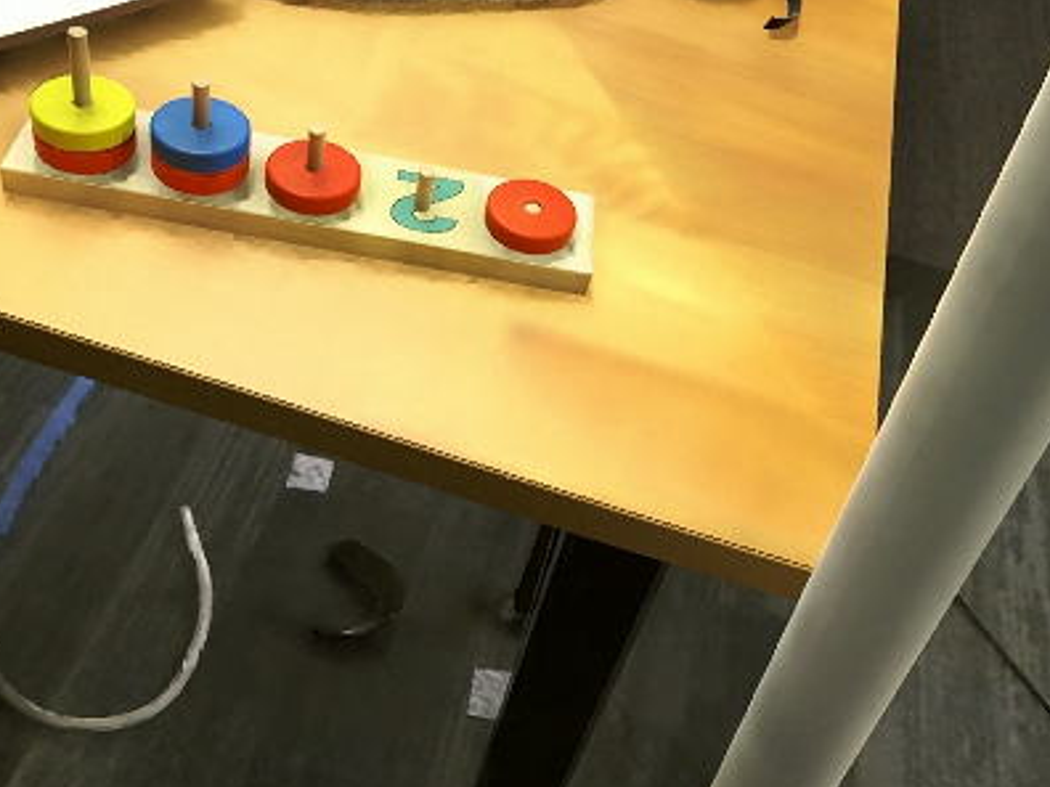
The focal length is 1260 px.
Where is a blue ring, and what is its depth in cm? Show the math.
Pixel: (229, 141)
Edge pixels: (148, 135), (251, 135)
Apparent size = 251 - 148 = 103 px
Physical size ~ 3.5 cm
Depth = focal length * physical size / apparent size = 1260 * 3.5 / 103 = 42.8 cm
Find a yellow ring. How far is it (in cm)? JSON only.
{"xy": [120, 117], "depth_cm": 44.5}
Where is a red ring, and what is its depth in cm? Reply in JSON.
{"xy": [70, 160], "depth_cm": 44.2}
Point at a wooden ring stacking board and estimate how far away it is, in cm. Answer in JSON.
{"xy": [452, 226], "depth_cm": 47.4}
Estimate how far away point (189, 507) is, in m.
1.37
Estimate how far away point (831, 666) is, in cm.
32.3
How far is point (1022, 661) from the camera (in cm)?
148.7
